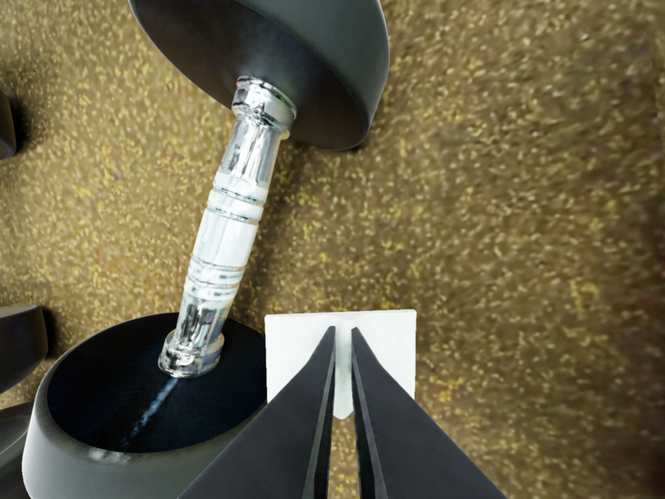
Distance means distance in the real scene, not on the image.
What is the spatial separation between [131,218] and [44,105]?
0.481 feet

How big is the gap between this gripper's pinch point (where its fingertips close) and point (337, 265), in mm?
65

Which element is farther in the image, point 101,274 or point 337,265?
point 101,274

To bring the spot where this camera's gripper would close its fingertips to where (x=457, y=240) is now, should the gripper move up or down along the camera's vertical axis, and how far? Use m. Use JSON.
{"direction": "up", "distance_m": 0.049}

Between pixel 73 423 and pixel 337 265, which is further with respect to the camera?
pixel 337 265

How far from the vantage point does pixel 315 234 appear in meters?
0.164

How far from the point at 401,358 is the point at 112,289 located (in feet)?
0.866

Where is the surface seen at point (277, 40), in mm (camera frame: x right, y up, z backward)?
(-18, 69, -70)

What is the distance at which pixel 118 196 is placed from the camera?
19.6 centimetres

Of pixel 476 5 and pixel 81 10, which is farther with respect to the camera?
pixel 81 10

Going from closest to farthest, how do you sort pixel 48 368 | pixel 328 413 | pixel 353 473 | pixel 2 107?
1. pixel 328 413
2. pixel 353 473
3. pixel 2 107
4. pixel 48 368

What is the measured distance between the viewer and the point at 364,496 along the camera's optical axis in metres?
0.065

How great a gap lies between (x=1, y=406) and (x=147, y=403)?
34.7 cm

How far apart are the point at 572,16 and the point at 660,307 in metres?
0.182

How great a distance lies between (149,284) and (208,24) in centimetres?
20.6

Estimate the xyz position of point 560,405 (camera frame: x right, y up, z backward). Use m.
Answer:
(0.150, -0.103, -0.140)

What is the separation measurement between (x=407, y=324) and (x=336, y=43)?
11.9 cm

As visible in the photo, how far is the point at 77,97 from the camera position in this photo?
7.81 inches

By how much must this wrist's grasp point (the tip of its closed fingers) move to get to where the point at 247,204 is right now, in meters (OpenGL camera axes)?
(-0.049, 0.066, -0.004)

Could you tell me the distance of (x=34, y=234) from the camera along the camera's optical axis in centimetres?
21.8

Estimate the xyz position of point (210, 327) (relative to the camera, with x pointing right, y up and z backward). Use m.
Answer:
(-0.068, -0.044, -0.118)

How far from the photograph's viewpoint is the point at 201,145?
0.582 ft

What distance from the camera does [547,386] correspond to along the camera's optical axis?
14.0 centimetres

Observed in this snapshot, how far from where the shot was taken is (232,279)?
0.383 ft

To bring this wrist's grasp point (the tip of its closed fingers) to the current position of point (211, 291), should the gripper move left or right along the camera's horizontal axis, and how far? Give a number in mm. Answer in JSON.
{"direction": "left", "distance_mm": 69}

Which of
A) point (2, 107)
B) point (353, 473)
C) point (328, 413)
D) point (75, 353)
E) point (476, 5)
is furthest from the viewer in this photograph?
point (2, 107)

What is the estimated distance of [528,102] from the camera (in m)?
0.133
